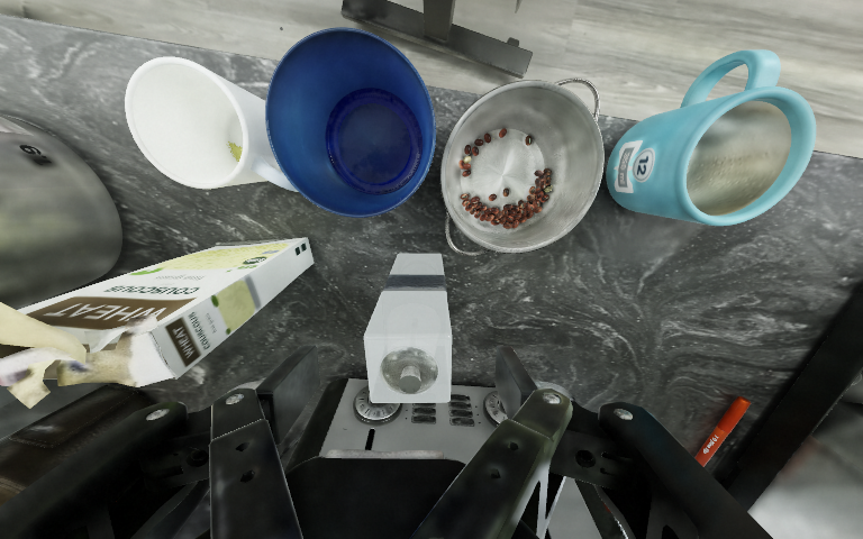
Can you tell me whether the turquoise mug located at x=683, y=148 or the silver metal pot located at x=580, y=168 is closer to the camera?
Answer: The closer one is the turquoise mug.
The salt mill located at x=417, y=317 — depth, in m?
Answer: Roughly 0.153 m.
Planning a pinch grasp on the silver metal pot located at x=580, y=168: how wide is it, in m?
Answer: I'd put it at 0.120 m.
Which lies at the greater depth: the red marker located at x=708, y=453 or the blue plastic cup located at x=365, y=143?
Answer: I'd go with the red marker.
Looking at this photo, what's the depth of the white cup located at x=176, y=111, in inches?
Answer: Around 7.3 in.
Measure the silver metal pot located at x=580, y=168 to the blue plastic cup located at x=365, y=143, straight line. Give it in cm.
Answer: About 17.2 cm apart.
